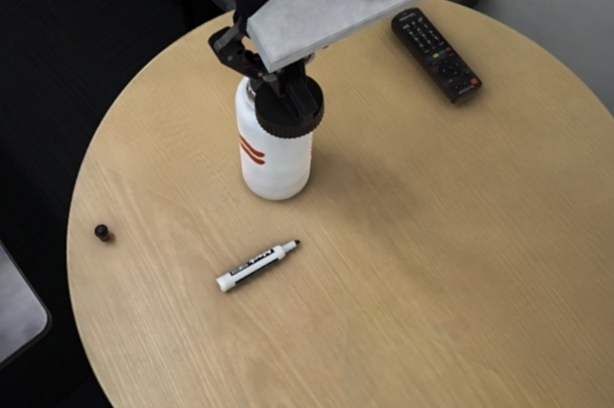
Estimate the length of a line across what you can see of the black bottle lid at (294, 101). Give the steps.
Real size ≈ 7.1 cm
Endpoints: (260, 127), (317, 84)
Apparent size = sqrt((317 - 260)^2 + (127 - 84)^2) = 71 px
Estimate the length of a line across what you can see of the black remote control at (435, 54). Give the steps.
Real size ≈ 5.0 cm
Endpoints: (421, 66), (449, 43)
Apparent size = sqrt((449 - 421)^2 + (66 - 43)^2) = 36 px
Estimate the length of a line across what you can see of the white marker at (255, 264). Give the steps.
Real size ≈ 11.7 cm
Endpoints: (219, 285), (299, 241)
Apparent size = sqrt((299 - 219)^2 + (285 - 241)^2) = 91 px
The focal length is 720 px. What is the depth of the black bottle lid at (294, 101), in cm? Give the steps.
Depth = focal length * real size / apparent size = 720 * 7.1 / 71 = 72.0 cm
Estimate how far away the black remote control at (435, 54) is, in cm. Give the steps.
Depth = focal length * real size / apparent size = 720 * 5.0 / 36 = 100.0 cm
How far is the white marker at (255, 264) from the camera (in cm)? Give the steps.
Depth = focal length * real size / apparent size = 720 * 11.7 / 91 = 92.6 cm
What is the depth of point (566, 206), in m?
0.925
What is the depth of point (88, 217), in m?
0.972
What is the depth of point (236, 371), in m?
0.867
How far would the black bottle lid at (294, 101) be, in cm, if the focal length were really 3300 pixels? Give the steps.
Depth = focal length * real size / apparent size = 3300 * 7.1 / 71 = 330.0 cm
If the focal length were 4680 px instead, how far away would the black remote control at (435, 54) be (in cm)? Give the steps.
Depth = focal length * real size / apparent size = 4680 * 5.0 / 36 = 650.0 cm
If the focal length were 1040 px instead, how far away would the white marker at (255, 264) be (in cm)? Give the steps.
Depth = focal length * real size / apparent size = 1040 * 11.7 / 91 = 133.7 cm
